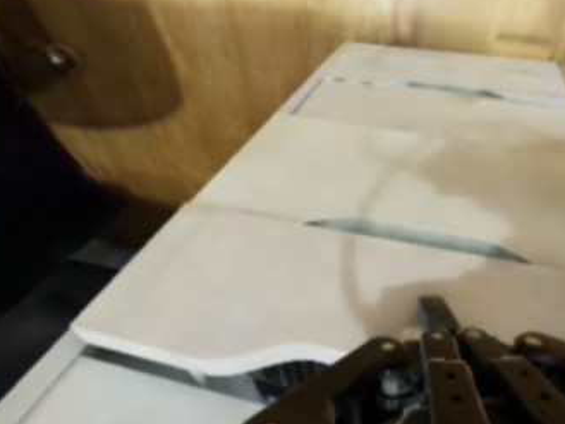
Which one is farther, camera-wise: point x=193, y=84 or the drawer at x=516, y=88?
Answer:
Point x=193, y=84.
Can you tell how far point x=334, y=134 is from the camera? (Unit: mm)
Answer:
~328 millimetres.
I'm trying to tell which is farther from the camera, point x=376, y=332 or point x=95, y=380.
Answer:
Point x=95, y=380.
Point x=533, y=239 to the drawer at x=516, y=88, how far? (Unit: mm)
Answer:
~317 millimetres.
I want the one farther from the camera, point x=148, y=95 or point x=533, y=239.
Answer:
Point x=148, y=95.
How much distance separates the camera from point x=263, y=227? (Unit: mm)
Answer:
~228 millimetres.
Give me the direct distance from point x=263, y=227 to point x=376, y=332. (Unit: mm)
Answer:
~103 millimetres.
